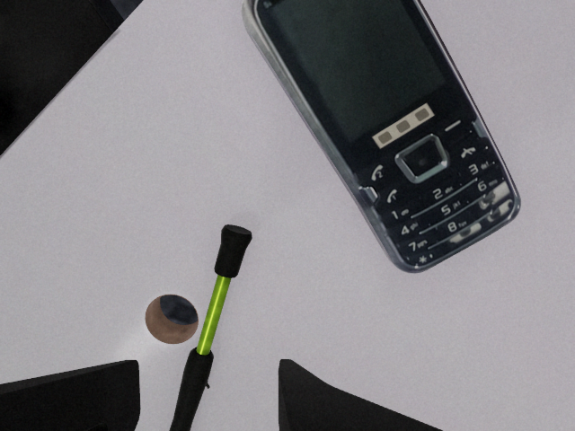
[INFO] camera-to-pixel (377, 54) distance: 4.7 in.
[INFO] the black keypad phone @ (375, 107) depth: 4.8 in.
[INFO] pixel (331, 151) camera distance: 4.9 in.
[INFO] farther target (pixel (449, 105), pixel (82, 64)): Pixel (82, 64).
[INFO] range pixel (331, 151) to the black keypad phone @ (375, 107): 0.8 in.
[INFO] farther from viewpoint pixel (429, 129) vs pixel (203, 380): Pixel (203, 380).
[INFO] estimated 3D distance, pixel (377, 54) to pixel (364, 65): 0.2 in.
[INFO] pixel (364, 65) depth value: 4.7 in.
